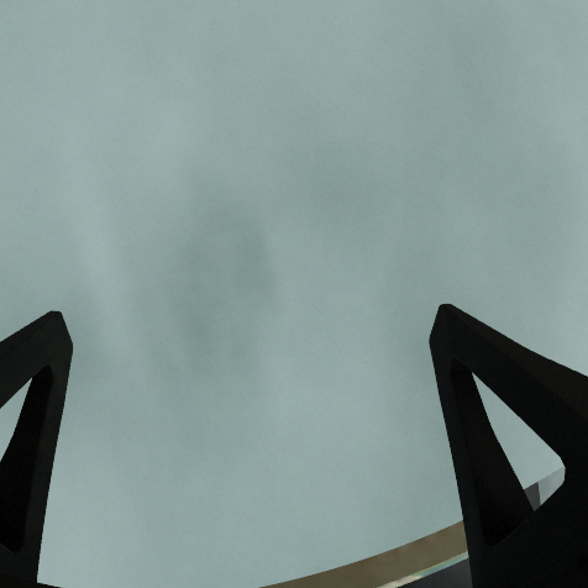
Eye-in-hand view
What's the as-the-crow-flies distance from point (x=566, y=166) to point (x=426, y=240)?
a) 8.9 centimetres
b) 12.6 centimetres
a)

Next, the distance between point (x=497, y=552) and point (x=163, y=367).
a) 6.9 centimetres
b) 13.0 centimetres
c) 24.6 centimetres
b)

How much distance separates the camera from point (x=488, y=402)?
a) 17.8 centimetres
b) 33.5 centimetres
a)

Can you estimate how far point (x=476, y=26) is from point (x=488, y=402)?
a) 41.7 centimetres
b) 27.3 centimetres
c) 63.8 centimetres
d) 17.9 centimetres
d)

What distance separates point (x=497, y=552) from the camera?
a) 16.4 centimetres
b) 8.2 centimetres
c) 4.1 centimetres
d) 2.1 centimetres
b)

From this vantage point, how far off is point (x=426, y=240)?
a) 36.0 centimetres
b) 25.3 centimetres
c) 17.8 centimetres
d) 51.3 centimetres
c)

